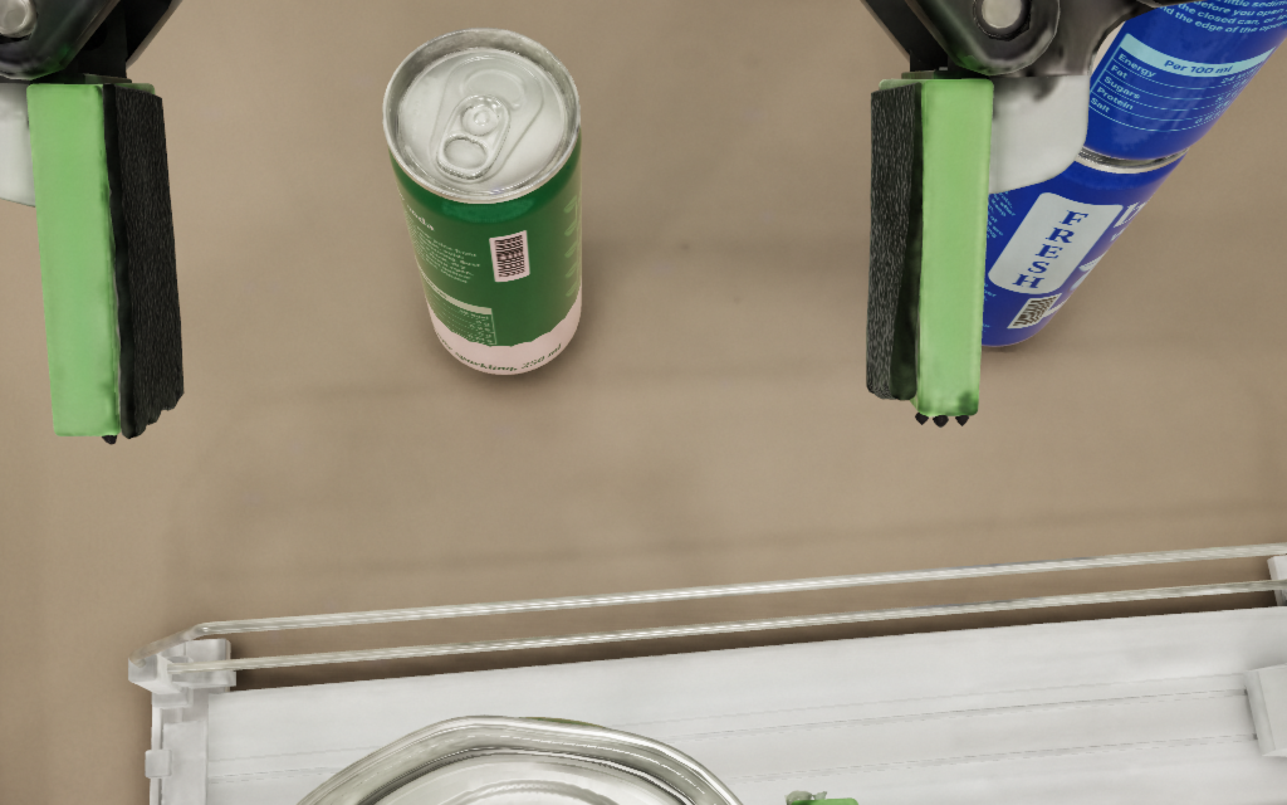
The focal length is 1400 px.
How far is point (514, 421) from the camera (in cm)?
47.3
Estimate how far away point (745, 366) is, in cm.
48.3
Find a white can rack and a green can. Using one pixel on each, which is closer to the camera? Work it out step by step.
White can rack: at (895, 712), depth: about 43.7 cm
Green can: at (469, 176), depth: about 35.8 cm
Comparison: 35.8 < 43.7
Closer: green can
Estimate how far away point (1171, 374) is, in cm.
48.9
